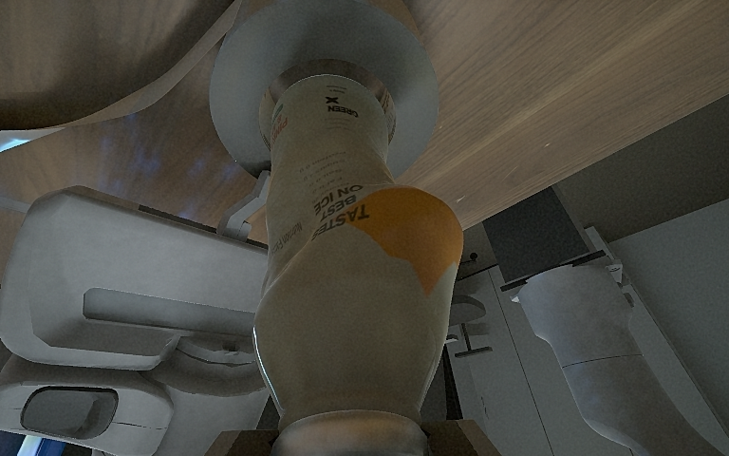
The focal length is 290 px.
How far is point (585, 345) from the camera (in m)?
0.436
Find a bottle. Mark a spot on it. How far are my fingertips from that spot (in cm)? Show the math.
Where the fingertips would meet: at (350, 450), depth ≈ 7.8 cm
Bottle: at (380, 266), depth ≈ 7.8 cm
Ahead = object depth - fingertip depth = 7.8 - 7.8 = 0.0 cm
Right of the fingertips ≈ 0.8 cm
Down from the fingertips ≈ -4.9 cm
Straight-line distance = √(ahead² + right² + down²) = √(0.0² + 0.8² + (-4.9)²) = 5.0 cm
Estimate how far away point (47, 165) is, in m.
0.236
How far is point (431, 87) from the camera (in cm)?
15.6
